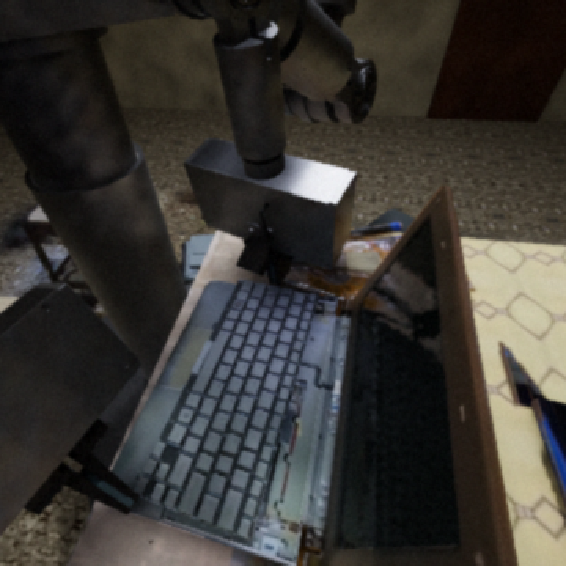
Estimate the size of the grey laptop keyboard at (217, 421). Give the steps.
Actual size ≈ 24.8 cm
Opposite edges: (191, 517), (256, 283)
Size in the image = √((256 - 191)² + (517 - 283)²) = 243 px
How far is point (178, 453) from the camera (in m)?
0.306
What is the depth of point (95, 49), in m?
0.374
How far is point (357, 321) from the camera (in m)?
0.371
